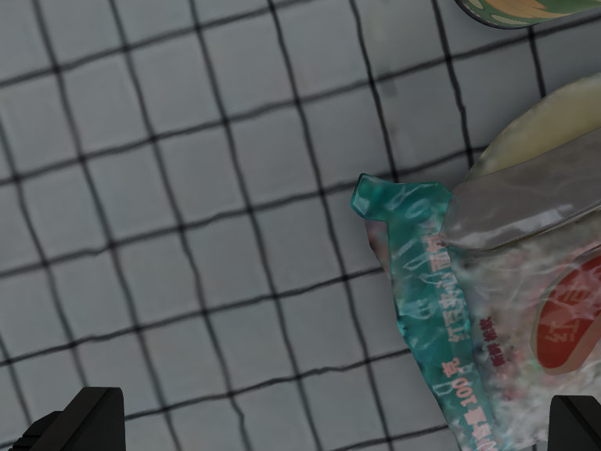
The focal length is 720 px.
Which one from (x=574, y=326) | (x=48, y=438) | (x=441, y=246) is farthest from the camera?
(x=441, y=246)

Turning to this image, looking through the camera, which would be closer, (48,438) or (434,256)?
(48,438)

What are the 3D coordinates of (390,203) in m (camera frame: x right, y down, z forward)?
(0.042, -0.010, 0.343)

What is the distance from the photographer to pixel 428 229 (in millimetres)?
344

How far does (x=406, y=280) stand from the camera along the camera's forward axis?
0.35 m

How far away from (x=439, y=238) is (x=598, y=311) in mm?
77

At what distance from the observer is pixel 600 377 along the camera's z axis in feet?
1.07

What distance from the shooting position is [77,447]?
4.71 inches

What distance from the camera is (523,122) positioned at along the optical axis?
1.158 ft

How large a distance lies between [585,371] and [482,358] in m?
0.05

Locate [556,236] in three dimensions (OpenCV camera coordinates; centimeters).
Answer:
(11.5, 0.5, 32.4)

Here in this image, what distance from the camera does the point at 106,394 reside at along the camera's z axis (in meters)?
0.14

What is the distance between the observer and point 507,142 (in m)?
0.36

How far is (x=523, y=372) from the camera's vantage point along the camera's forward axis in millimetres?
336

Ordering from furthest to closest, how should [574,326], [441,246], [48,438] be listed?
1. [441,246]
2. [574,326]
3. [48,438]

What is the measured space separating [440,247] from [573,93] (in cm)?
9.8

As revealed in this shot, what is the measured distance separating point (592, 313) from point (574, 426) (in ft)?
0.68

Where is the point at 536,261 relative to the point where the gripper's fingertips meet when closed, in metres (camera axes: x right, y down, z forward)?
(0.099, -0.025, 0.176)

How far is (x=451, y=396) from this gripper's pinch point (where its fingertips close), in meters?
0.21

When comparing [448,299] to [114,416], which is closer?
[114,416]

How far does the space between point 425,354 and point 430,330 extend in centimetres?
1.2

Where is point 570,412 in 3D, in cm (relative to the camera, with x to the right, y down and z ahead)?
(4.9, 3.4, 13.1)

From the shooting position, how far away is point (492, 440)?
0.35 m

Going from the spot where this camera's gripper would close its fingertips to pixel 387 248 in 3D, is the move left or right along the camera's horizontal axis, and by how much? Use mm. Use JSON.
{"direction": "right", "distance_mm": 35}

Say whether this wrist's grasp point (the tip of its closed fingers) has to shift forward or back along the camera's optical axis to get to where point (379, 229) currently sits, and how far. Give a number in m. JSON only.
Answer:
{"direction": "forward", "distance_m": 0.195}

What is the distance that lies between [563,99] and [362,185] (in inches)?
4.20
